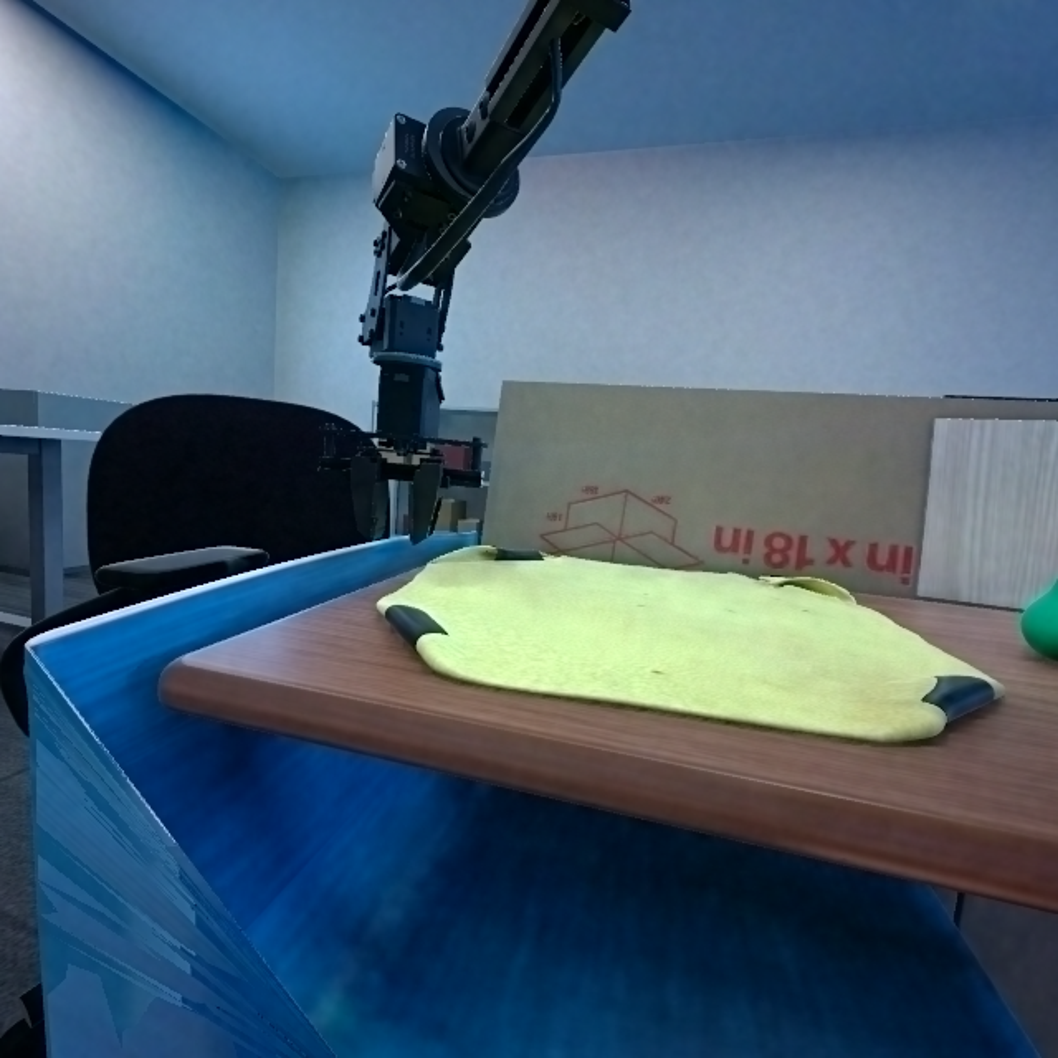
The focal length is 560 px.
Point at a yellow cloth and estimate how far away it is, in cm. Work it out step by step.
Position in the image: (519, 630)
Edges: (387, 595), (999, 682)
Size in pixels = √((999 − 387)² + (682 − 595)²) = 618 px
Actual size ≈ 28.1 cm
Distance = focal length × actual size ÷ size in pixels = 560 × 28.1 ÷ 618 = 25.5 cm
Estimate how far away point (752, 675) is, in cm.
22.8
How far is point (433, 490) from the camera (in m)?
0.33
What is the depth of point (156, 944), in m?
0.17
